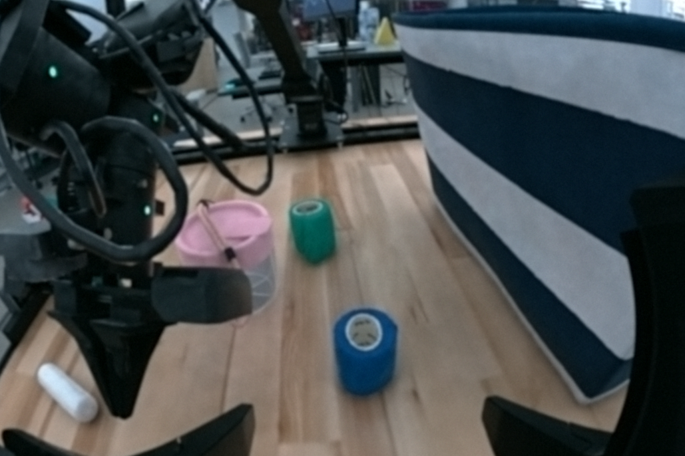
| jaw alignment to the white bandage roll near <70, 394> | Left by 231 mm and down by 87 mm. |
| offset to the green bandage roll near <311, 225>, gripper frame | Left by 42 mm, up by 52 mm and forward by 260 mm. |
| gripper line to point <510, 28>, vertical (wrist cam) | Up by 156 mm. |
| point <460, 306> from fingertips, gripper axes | Right by 102 mm, down by 23 mm and forward by 205 mm. |
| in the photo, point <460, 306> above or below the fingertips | Above. |
